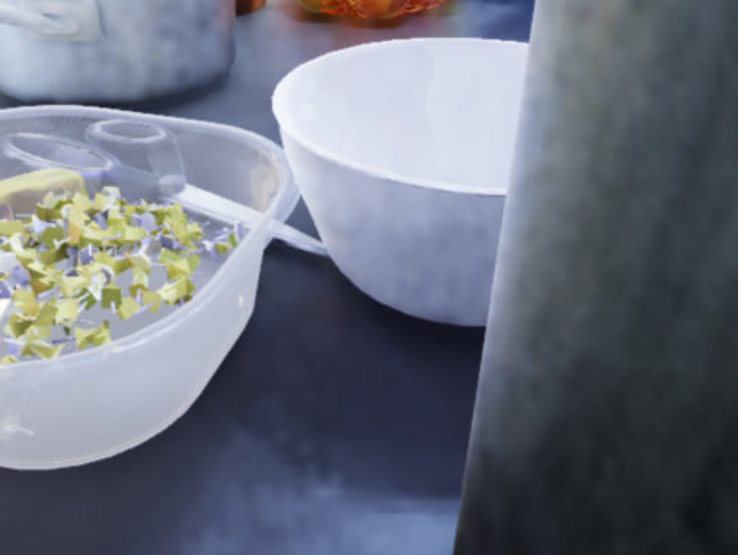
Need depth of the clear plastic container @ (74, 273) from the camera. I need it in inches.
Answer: 12.1 inches
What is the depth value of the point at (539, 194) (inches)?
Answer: 4.8 inches
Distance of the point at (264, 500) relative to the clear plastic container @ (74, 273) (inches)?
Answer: 5.7 inches
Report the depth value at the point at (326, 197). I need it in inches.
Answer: 10.2 inches
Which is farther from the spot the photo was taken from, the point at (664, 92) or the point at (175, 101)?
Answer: the point at (175, 101)
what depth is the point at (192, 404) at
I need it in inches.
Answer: 10.1 inches
